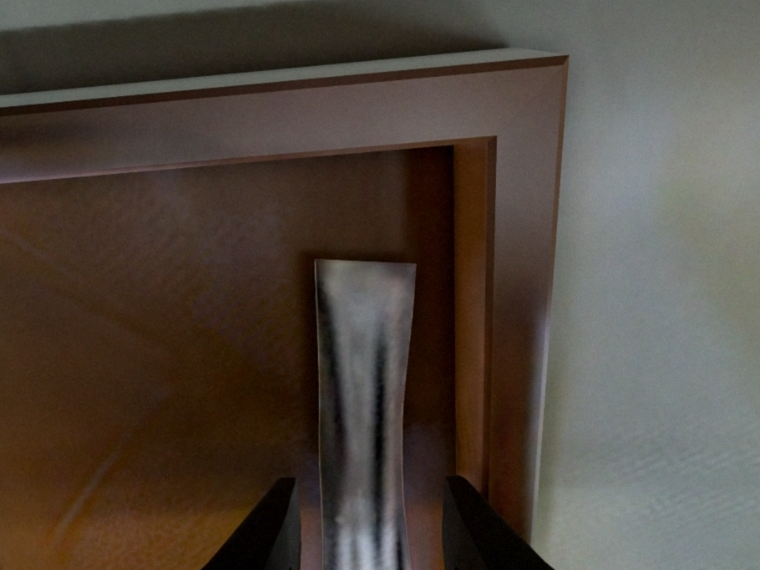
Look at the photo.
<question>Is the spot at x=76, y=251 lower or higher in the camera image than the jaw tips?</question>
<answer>higher</answer>
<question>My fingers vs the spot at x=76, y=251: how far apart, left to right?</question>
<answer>left 5 cm</answer>
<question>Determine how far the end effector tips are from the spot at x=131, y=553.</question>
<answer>approx. 6 cm</answer>
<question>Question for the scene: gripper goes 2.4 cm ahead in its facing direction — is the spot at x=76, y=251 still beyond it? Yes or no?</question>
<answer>no</answer>
